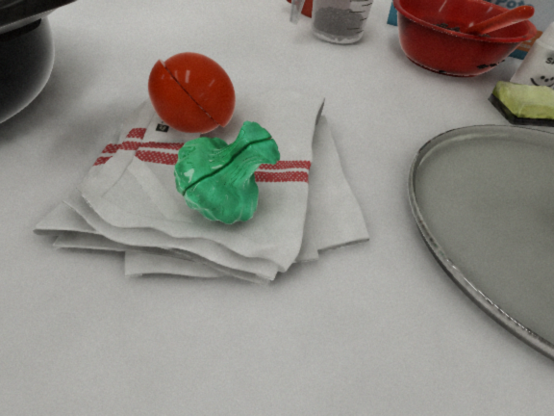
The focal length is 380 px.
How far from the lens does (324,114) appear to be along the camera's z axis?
0.359 meters

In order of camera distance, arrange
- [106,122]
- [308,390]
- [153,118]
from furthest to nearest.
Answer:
[106,122]
[153,118]
[308,390]

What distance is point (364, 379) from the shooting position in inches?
7.21

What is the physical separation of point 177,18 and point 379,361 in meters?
0.479

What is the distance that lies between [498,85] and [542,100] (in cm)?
4.5

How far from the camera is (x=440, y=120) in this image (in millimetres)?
373

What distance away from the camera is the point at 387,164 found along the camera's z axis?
1.023 feet

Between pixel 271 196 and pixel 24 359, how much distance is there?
0.152m

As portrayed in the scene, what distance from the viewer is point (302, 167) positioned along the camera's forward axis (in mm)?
259

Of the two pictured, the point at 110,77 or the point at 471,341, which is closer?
the point at 471,341

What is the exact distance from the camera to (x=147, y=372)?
6.89 inches

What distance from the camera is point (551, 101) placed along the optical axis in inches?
14.83

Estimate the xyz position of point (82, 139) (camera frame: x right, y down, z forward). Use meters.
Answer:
(-0.151, -0.053, 0.293)

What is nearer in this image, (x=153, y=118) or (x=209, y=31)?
(x=153, y=118)

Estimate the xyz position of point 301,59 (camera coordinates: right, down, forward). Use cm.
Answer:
(2.9, -17.4, 44.4)

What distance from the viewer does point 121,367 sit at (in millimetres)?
175
